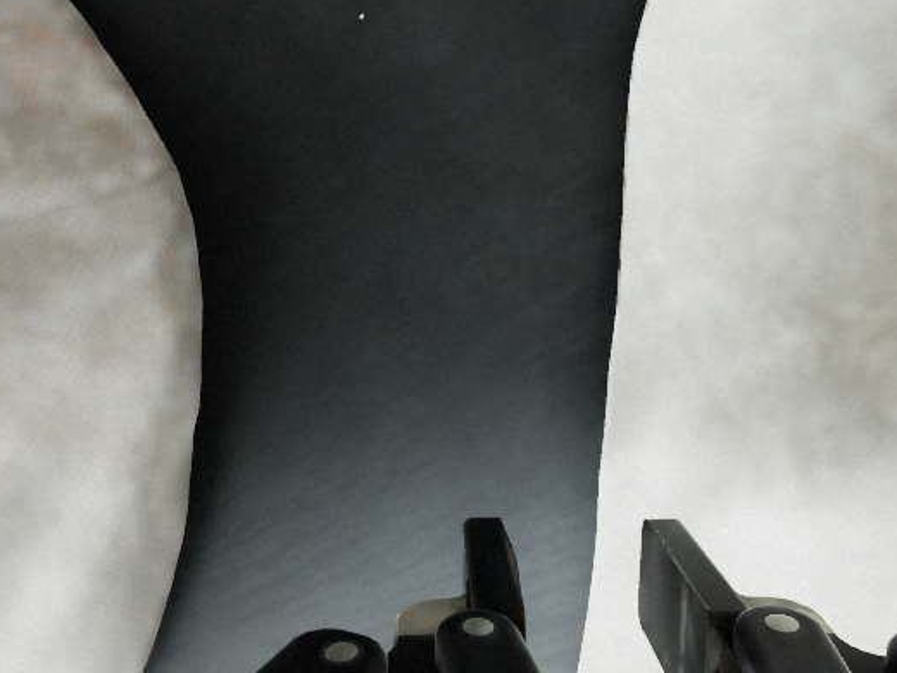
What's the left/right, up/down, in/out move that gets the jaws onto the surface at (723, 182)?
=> right 3.0 centimetres, then up 7.2 centimetres, then forward 1.4 centimetres
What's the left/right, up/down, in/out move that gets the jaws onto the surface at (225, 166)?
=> left 7.9 centimetres, then up 7.5 centimetres, then forward 8.4 centimetres
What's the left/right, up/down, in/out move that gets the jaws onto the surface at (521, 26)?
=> left 0.5 centimetres, then up 10.5 centimetres, then forward 4.6 centimetres
